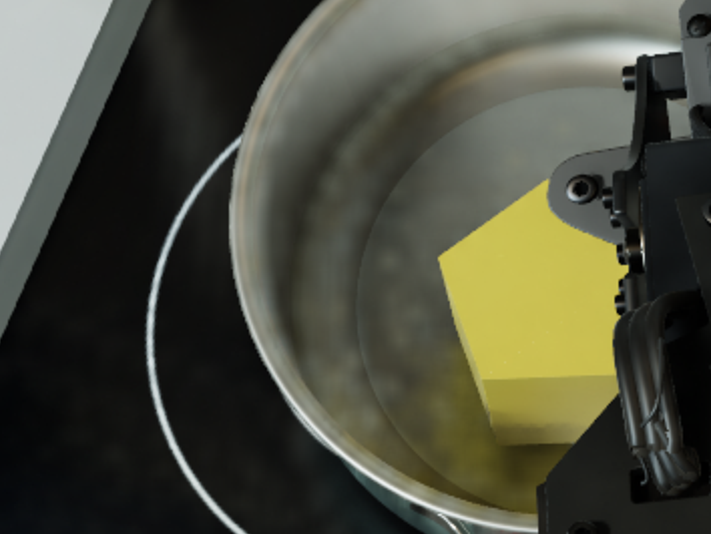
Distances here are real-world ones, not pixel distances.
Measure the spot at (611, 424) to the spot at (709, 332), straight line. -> Around 0.019m.
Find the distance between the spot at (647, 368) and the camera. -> It's roughly 0.670m from the lens.
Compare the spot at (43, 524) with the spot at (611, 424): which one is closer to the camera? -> That would be the spot at (611, 424).
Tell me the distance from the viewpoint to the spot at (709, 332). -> Estimated at 0.680m.
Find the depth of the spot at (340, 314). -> Close to 0.928m.
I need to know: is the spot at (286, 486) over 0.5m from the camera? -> yes
